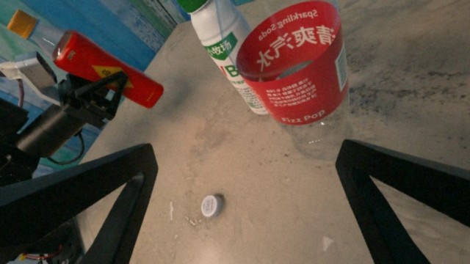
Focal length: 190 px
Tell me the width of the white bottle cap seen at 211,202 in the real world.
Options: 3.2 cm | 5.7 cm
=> 3.2 cm
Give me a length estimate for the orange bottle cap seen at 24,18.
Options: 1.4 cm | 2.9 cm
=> 2.9 cm
